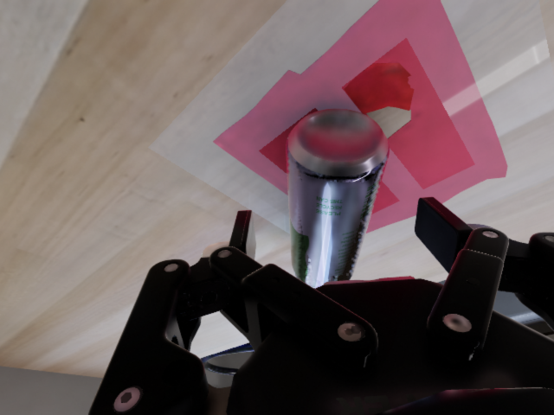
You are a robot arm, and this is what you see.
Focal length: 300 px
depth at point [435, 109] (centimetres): 16.9
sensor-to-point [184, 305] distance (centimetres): 10.8
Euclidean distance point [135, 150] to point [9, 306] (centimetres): 33.6
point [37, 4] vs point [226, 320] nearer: point [37, 4]
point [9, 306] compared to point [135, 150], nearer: point [135, 150]
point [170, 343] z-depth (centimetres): 7.6
